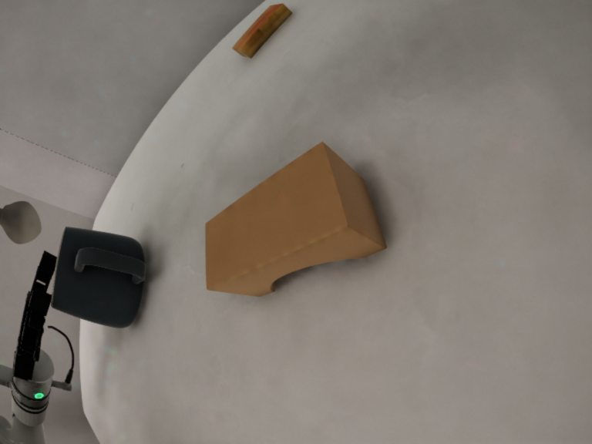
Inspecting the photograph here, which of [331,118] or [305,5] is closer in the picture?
[331,118]

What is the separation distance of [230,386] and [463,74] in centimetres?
16.9

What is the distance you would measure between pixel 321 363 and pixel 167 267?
145 millimetres

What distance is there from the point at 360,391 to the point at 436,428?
1.10 inches

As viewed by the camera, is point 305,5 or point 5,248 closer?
point 305,5

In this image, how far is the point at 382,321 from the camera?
7.4 centimetres

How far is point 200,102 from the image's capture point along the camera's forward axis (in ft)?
0.813

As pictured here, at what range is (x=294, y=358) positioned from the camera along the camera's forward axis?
3.55 inches

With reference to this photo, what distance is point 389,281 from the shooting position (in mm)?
77

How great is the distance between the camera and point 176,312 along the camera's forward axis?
15.6 centimetres

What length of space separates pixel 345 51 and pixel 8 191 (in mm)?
953

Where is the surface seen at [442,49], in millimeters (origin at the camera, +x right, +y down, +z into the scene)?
(63, -74, 83)

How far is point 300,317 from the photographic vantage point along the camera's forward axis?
3.71 inches

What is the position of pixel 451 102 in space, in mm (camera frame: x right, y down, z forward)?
(57, -44, 77)

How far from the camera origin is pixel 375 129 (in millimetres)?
96

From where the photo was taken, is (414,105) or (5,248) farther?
(5,248)

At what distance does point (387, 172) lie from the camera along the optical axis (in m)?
0.088
